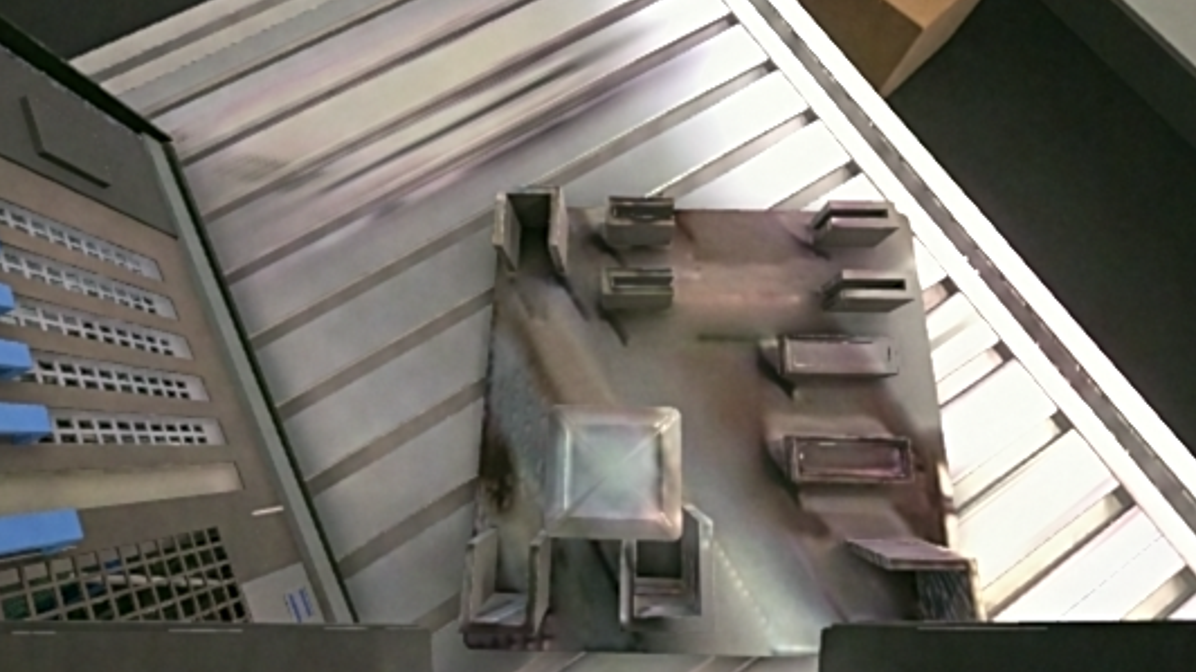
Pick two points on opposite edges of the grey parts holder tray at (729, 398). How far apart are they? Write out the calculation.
Actual size ≈ 21.9 cm
Edge pixels: (483, 417), (941, 427)
Size in the image = √((941 − 483)² + (427 − 417)²) = 458 px
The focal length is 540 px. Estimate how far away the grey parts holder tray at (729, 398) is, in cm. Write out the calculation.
Depth = focal length × actual size ÷ size in the image = 540 × 21.9 ÷ 458 = 25.8 cm
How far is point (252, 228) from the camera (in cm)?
29.6
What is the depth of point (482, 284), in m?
0.286
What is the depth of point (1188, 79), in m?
1.142
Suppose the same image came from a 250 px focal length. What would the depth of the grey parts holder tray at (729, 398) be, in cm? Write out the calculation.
Depth = focal length × actual size ÷ size in the image = 250 × 21.9 ÷ 458 = 12.0 cm
